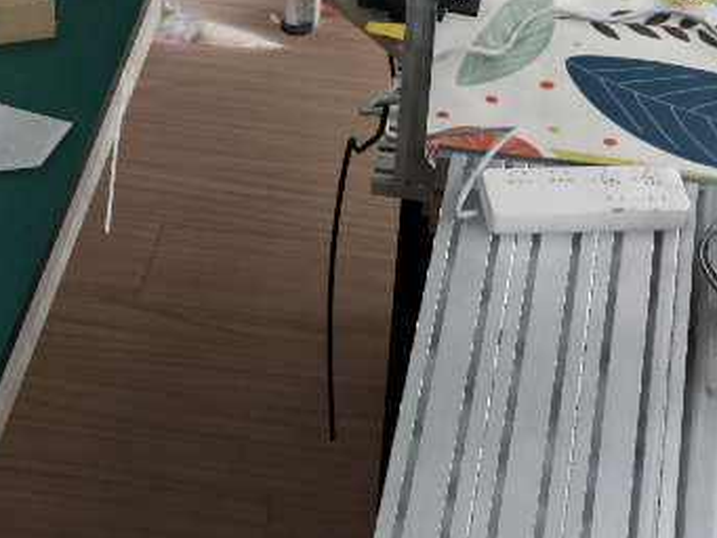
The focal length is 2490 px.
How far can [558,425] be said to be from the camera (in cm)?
223.7

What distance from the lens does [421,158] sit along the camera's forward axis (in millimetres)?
2622

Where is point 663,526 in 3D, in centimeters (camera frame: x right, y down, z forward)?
(26.3, 22.2, 214.0)

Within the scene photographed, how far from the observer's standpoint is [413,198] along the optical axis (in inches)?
104.46

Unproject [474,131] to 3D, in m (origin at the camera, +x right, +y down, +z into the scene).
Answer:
(0.122, -0.145, 2.628)

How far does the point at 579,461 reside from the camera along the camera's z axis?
2201mm

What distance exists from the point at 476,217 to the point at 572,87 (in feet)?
1.249

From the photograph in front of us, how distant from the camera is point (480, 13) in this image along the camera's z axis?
287.6cm

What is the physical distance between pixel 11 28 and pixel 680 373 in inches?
36.01

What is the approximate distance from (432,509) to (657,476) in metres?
0.207

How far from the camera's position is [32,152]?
8.604ft

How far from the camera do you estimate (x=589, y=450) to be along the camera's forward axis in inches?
87.13

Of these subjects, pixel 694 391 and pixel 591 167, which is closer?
pixel 694 391

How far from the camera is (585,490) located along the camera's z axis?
2172 millimetres

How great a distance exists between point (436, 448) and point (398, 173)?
504mm

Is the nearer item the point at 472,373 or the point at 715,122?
the point at 472,373
